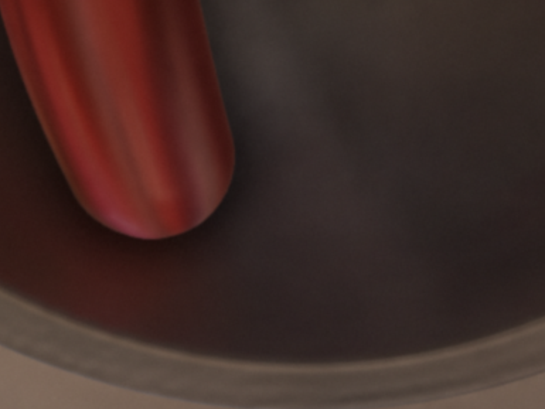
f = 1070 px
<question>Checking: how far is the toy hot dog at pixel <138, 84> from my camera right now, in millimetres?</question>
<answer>144 millimetres</answer>
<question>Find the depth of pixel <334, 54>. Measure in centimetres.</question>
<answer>18.6 centimetres</answer>
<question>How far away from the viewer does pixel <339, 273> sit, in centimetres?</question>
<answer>17.3 centimetres</answer>
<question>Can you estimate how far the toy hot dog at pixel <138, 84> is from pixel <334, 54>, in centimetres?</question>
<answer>5.2 centimetres</answer>
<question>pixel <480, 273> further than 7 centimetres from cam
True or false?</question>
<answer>true</answer>
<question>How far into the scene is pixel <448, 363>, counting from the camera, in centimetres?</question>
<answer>16.1 centimetres</answer>
